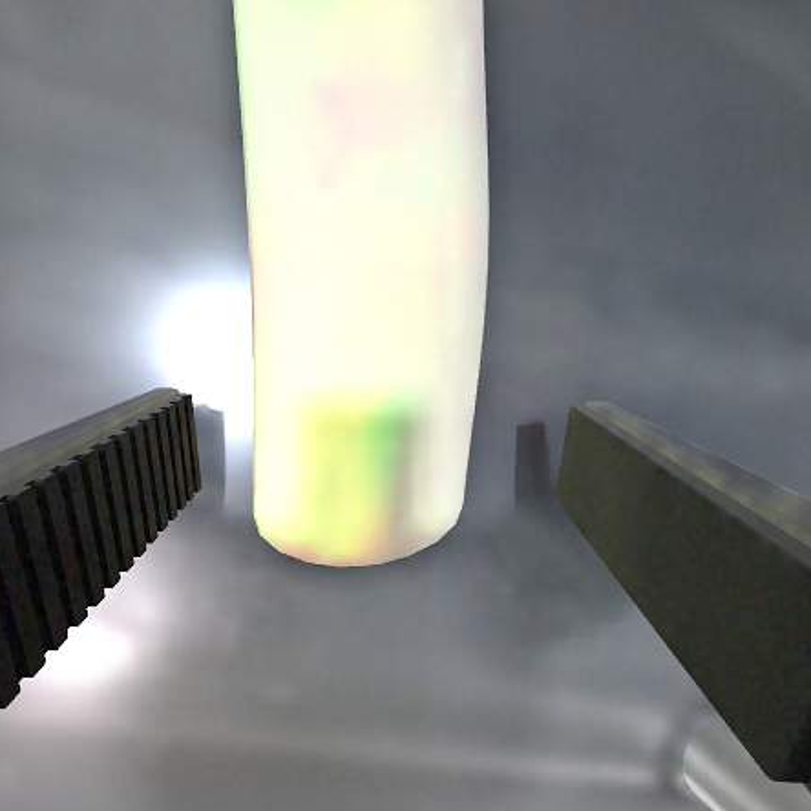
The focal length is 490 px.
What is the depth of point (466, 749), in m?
0.141
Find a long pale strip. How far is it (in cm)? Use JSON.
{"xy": [379, 145], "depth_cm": 11.3}
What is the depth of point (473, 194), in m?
0.118
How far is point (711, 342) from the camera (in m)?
0.139
